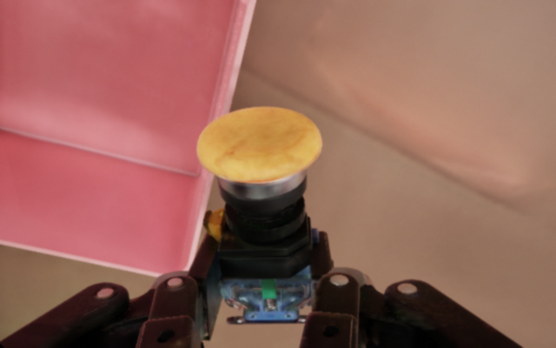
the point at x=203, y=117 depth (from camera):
0.301 metres
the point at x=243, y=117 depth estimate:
0.131 metres
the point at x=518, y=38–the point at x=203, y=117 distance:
0.220 metres
